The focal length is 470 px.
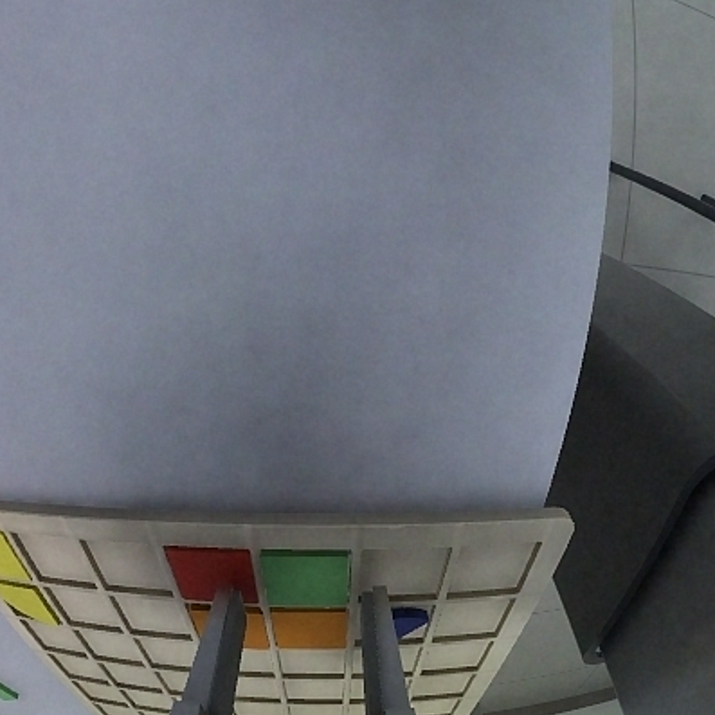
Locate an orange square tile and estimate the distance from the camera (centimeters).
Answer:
(325, 625), 13.7 centimeters

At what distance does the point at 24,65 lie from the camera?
2.71 inches

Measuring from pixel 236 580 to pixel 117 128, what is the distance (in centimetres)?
12.4

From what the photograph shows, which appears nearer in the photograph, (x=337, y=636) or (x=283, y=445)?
(x=283, y=445)

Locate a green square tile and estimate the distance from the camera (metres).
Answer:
(330, 566), 0.123 metres

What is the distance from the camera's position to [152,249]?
0.091 meters

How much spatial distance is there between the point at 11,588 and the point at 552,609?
1.692 metres

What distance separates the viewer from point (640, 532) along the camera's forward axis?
6.64 inches

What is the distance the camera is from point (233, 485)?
0.119m

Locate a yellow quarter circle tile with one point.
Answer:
[20, 598]

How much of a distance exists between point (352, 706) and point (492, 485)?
14.9 cm

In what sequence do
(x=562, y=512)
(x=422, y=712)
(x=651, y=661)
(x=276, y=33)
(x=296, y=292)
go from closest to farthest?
(x=276, y=33) < (x=296, y=292) < (x=562, y=512) < (x=651, y=661) < (x=422, y=712)

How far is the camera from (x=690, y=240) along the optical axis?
2.723 feet

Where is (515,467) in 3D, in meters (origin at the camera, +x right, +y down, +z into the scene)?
(0.044, 0.029, 0.121)

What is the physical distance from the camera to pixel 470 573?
13.5 cm

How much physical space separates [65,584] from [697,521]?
241mm

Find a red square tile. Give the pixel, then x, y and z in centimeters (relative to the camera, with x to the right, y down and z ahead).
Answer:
(188, 568), at (-5.1, 6.1, 12.2)

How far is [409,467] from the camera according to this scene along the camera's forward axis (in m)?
0.119

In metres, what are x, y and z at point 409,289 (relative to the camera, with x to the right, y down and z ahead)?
(0.011, -0.015, 0.098)

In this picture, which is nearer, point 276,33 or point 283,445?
point 276,33

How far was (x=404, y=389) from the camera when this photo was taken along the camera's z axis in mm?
109
